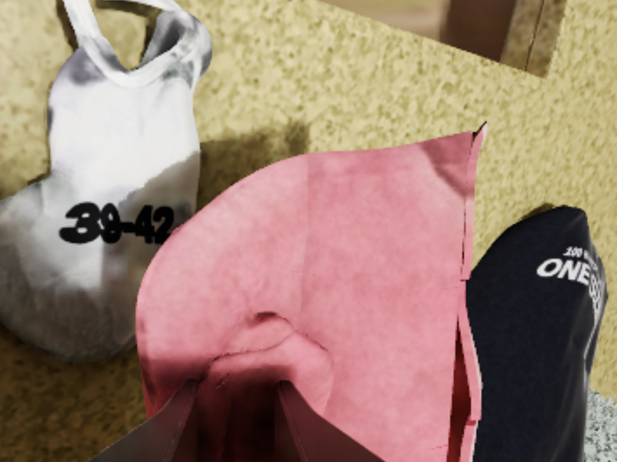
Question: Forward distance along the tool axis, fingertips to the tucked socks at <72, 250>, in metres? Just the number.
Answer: 0.063

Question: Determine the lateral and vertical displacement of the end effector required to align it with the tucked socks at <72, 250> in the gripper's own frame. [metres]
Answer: 0.062 to the left, 0.031 up

